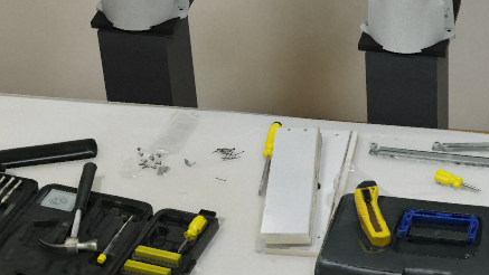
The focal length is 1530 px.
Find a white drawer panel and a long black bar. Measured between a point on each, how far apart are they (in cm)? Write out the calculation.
White drawer panel: pixel (292, 142), depth ~ 276.5 cm
Long black bar: pixel (75, 149), depth ~ 281.4 cm
Difference across the image ~ 40.4 cm
Depth difference = 281.4 - 276.5 = 4.9 cm
Distance = sqrt(difference across the image**2 + depth difference**2) = sqrt(40.4**2 + 4.9**2) = 40.7 cm
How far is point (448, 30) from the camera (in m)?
2.97
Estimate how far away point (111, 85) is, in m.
3.08
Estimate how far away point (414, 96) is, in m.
2.96
